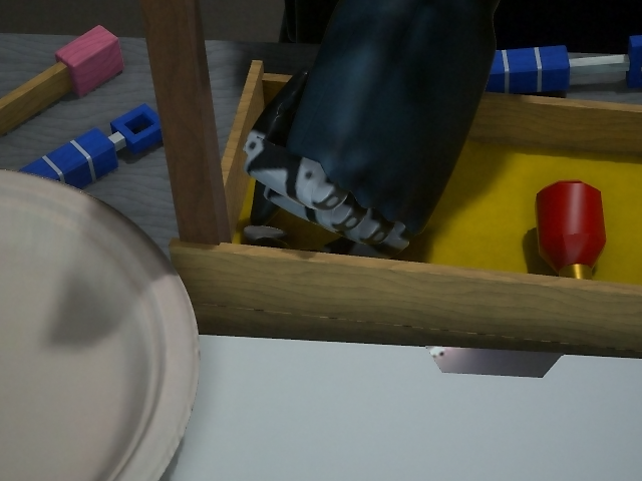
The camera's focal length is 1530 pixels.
1000 mm — is point [25, 4] closer than that to the camera?
=> no
800 mm — is point [118, 285] closer than that to the camera?
=> yes
800 mm — is point [503, 314] closer than that to the camera?
=> yes
300 mm — is point [269, 250] closer than that to the camera?
=> no
400 mm — is point [468, 253] closer than that to the camera?
=> no
